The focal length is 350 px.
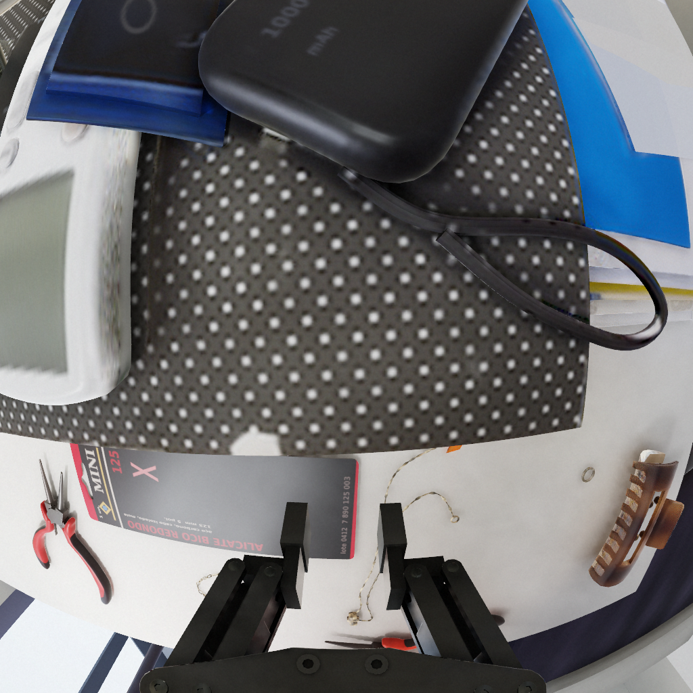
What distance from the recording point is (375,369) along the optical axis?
7.6 cm

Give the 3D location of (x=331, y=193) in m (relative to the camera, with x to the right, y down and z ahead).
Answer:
(-0.003, -0.033, 0.071)

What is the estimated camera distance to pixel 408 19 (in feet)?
0.148

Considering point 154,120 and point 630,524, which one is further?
point 630,524

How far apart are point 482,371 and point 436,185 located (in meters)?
0.043

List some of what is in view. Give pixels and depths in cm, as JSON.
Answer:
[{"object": "black power bank", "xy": [309, 88], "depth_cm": 4.8}]

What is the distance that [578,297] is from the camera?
0.073 m

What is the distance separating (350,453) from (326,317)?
1.23 inches

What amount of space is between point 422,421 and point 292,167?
0.065 metres

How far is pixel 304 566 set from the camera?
0.314ft

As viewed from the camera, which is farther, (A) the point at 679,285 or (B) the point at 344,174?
(A) the point at 679,285

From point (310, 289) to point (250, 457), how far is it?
0.134 m

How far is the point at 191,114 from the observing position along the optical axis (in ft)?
0.200

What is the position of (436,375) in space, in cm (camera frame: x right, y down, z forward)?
(2.0, 0.7, 7.6)

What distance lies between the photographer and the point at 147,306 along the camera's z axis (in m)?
0.074

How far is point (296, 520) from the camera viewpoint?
0.324ft

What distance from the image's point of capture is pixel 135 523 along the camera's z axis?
18.7cm

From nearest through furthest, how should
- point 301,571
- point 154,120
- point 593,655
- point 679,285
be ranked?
1. point 154,120
2. point 301,571
3. point 679,285
4. point 593,655
